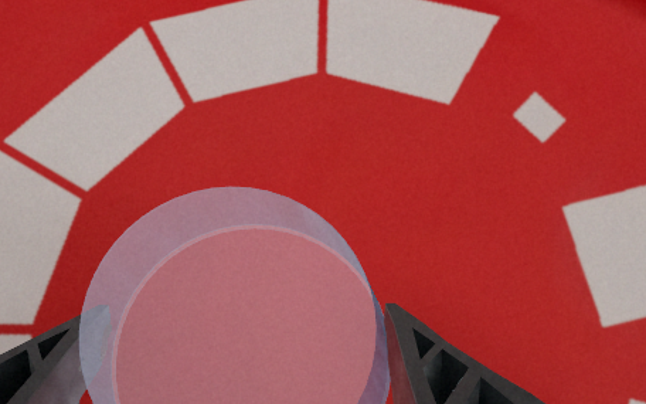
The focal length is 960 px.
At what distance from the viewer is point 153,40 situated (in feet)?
0.63

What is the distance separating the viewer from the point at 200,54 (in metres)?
0.19

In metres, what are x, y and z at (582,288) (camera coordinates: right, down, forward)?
(0.047, 0.016, 0.173)

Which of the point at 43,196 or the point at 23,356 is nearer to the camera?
the point at 23,356

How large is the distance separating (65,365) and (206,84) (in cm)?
7.9

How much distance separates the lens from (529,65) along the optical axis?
0.18 metres

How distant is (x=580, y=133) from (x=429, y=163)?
0.095 ft

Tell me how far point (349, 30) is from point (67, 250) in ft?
0.23

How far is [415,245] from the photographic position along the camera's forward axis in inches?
6.96

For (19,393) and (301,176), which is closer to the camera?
(19,393)

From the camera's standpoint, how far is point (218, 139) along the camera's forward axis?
18.4cm

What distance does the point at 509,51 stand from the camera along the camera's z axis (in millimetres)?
185

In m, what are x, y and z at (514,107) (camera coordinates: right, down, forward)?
(0.037, -0.018, 0.184)

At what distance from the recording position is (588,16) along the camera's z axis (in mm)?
185

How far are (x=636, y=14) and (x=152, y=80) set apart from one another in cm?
9.5

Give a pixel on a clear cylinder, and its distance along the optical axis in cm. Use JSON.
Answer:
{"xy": [211, 298], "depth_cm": 11.8}

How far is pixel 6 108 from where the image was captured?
7.38 inches
